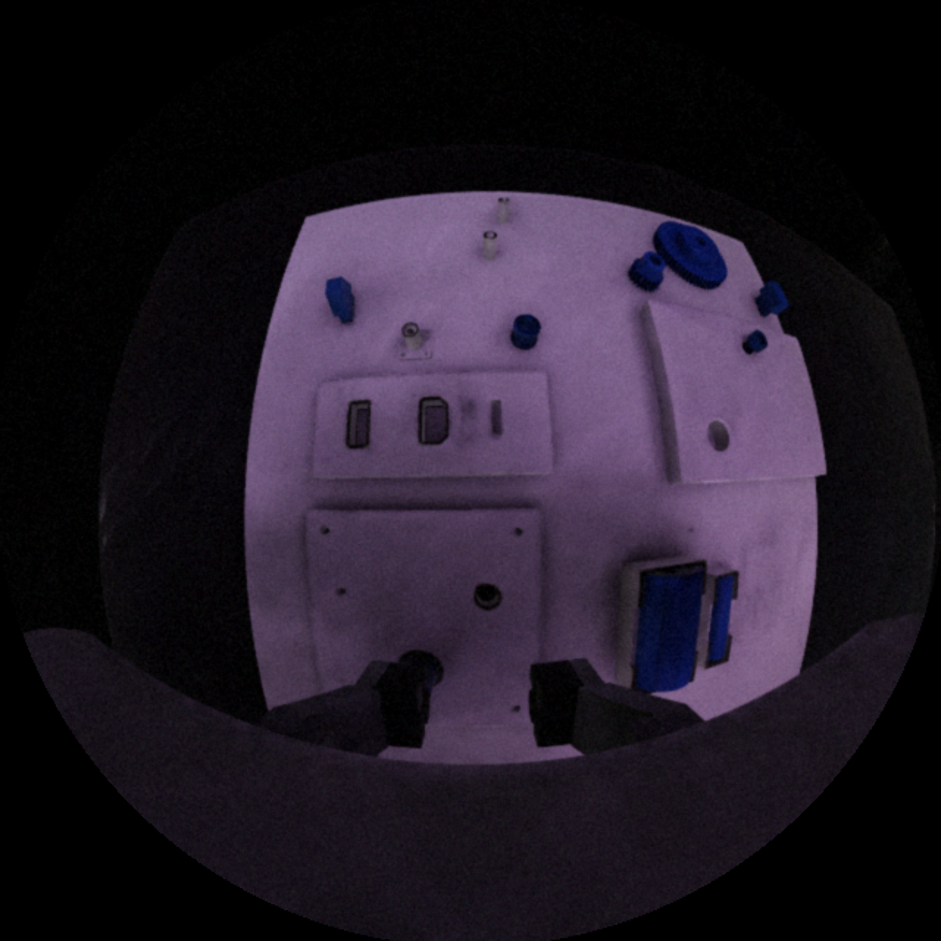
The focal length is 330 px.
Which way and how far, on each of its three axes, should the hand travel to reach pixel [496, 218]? Right 0.013 m / up 0.238 m / forward 0.076 m.
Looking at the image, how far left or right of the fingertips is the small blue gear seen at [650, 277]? Right 0.106 m.
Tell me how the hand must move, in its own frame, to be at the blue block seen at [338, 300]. Left 0.073 m / up 0.155 m / forward 0.054 m.
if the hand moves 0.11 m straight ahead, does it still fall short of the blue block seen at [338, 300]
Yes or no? No.
